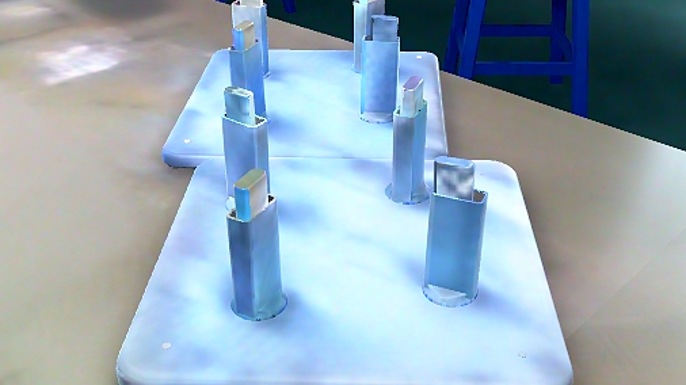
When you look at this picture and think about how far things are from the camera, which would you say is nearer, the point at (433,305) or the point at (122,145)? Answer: point at (433,305)
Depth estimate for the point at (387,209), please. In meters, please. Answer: 0.329
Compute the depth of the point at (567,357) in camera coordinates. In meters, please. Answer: 0.254
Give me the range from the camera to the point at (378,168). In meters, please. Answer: 0.358
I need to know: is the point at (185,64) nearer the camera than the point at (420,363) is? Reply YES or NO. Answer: NO
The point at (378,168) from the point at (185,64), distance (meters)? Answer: 0.195
